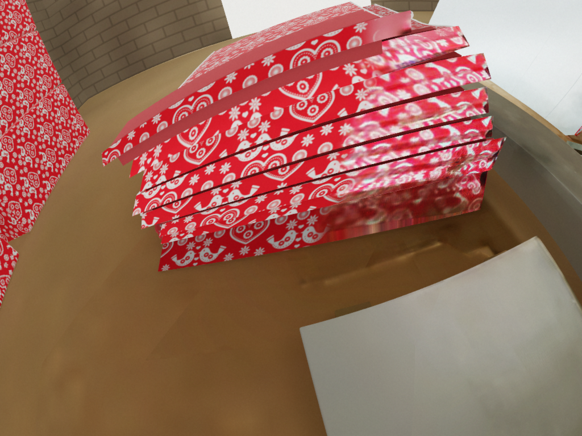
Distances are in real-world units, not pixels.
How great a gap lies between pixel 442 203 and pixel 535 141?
0.21m

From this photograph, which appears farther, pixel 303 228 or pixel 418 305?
pixel 303 228

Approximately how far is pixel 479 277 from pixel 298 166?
0.26 meters

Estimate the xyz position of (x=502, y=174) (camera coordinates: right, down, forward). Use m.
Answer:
(0.377, -0.078, 0.403)

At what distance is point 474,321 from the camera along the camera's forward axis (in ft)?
0.70

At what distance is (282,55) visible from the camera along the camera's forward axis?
0.30 metres

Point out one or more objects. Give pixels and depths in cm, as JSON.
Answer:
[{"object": "red patterned sheet", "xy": [346, 34], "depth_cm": 28.2}]

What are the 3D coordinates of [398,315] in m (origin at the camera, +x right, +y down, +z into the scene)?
(0.099, 0.090, 0.239)

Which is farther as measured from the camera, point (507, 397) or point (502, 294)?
point (502, 294)

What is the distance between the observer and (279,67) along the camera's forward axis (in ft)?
1.00

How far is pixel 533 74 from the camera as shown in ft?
1.79

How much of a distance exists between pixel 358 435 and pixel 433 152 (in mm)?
358

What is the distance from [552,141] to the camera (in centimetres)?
33.2

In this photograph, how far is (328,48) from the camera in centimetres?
29.2

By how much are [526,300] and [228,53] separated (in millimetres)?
813

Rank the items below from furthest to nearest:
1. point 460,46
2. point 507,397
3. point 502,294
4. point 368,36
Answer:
1. point 460,46
2. point 368,36
3. point 502,294
4. point 507,397

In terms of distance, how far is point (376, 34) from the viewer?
0.914 feet

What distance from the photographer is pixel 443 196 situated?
401mm
